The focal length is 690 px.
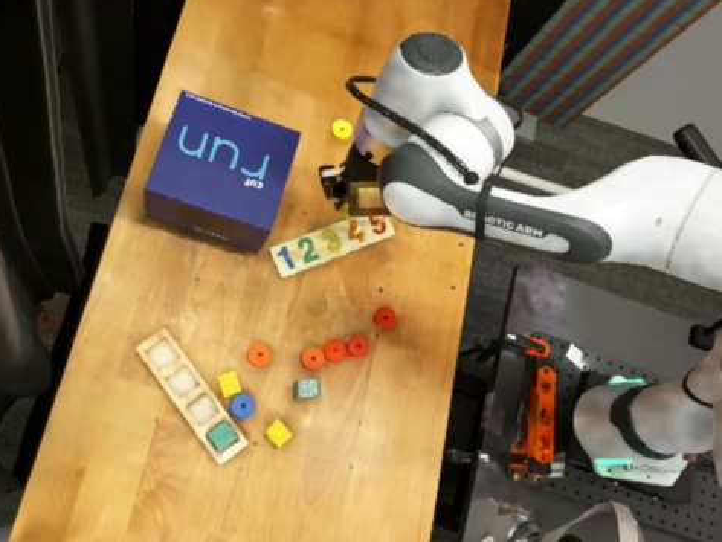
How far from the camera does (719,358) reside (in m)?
1.010

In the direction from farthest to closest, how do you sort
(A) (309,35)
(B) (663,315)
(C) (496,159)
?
(B) (663,315) > (A) (309,35) > (C) (496,159)

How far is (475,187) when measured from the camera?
0.734 metres

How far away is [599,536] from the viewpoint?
1.298m

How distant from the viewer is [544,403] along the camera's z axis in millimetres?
1271

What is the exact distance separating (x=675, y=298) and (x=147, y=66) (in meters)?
1.830

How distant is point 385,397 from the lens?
1112 millimetres

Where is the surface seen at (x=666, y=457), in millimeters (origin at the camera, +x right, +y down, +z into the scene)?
(491, 301, 1161)

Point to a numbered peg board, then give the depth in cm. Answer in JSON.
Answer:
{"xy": [310, 251], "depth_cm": 112.9}

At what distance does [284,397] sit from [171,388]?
17.2cm

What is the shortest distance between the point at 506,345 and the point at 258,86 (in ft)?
2.182

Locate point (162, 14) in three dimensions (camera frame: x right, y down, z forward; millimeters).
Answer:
(-428, -552, 1467)

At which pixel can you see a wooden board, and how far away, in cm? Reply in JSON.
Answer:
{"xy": [183, 373], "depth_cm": 102.5}

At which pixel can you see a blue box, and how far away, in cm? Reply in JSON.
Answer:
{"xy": [238, 197], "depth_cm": 100.0}

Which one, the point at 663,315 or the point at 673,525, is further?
the point at 663,315

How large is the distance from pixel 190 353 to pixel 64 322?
0.495 meters

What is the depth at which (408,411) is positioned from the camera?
3.667 feet

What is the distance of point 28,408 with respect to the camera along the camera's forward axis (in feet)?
5.647

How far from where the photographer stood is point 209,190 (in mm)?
990
